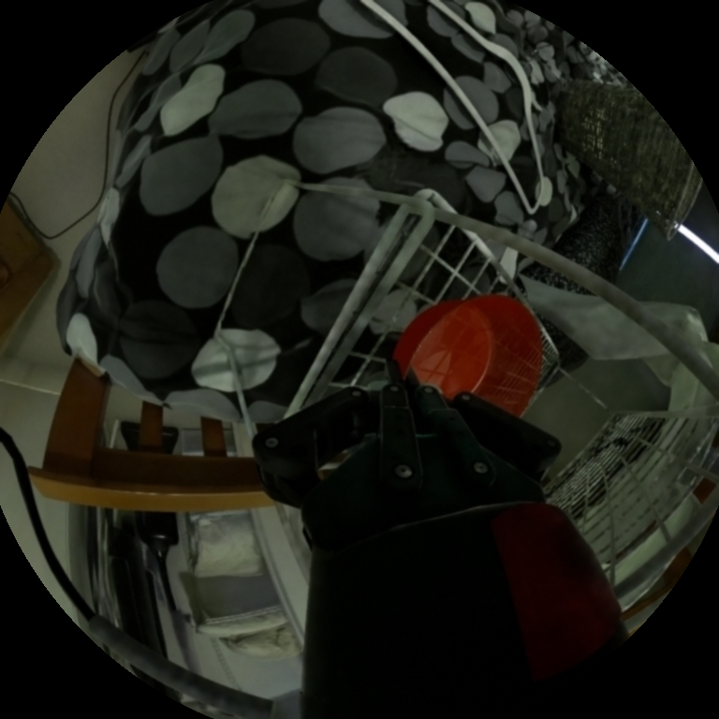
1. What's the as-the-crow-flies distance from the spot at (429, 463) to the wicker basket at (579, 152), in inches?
approximately 24.2 inches
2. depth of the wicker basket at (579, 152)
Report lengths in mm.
approximately 272 millimetres
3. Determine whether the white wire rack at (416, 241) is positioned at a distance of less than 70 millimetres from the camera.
no
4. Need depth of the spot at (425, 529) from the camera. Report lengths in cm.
approximately 3.9 centimetres
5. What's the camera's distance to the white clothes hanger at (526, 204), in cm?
approximately 32.7 centimetres
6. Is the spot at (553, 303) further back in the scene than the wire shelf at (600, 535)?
yes
